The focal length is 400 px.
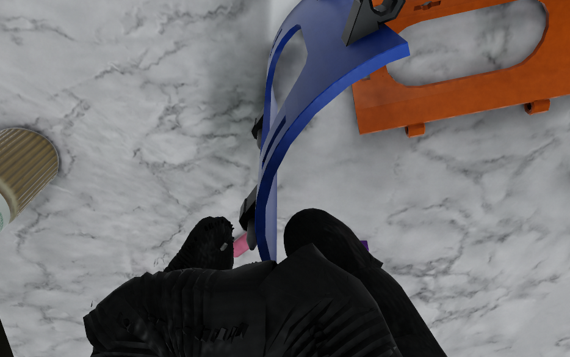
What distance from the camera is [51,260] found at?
401mm

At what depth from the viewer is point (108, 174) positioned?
350mm

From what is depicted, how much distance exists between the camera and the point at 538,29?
293mm

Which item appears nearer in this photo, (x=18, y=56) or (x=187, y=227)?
(x=18, y=56)

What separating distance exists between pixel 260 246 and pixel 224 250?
0.02 m

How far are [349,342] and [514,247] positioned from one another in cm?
41.9

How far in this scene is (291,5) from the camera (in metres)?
0.28

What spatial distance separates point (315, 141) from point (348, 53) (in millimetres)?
207

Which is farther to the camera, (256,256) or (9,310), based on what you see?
(9,310)

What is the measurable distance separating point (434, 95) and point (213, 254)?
241mm

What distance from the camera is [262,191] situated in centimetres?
13.8

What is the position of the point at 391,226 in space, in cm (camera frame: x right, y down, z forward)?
(10.3, 4.6, 38.4)

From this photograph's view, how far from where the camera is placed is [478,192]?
1.199ft

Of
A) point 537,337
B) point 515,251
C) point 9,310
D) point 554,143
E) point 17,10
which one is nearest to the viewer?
point 17,10

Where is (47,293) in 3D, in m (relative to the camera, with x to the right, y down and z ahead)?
(-0.258, 0.125, 0.425)

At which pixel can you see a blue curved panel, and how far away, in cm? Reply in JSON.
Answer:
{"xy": [333, 62], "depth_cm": 13.3}

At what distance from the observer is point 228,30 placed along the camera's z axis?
0.29 meters

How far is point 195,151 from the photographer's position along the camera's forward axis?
34.0cm
